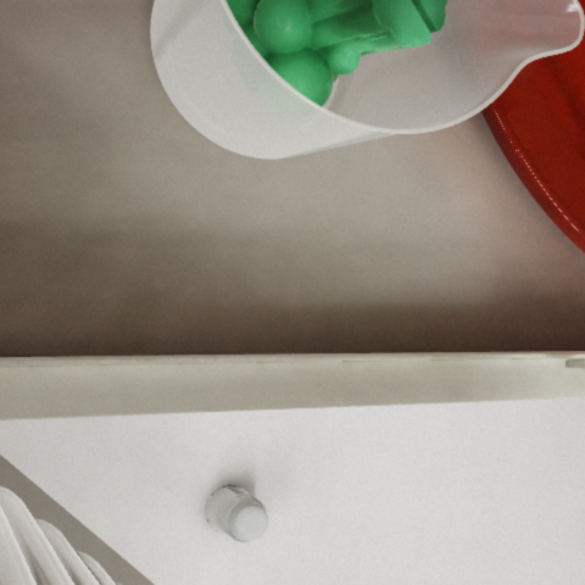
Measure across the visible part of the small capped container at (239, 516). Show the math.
Real size ~ 4.0 cm
Opposite edges: (223, 533), (250, 494)
Size in the image = sqrt((250 - 223)**2 + (533 - 494)**2) = 47 px
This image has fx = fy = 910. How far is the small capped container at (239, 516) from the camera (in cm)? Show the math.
Distance = focal length * real size / size in the image = 910 * 4.0 / 47 = 77.4 cm
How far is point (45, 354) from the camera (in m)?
0.244
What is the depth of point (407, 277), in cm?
29.1
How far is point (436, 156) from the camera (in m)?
0.298
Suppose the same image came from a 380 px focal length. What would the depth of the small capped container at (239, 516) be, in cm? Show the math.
Distance = focal length * real size / size in the image = 380 * 4.0 / 47 = 32.3 cm
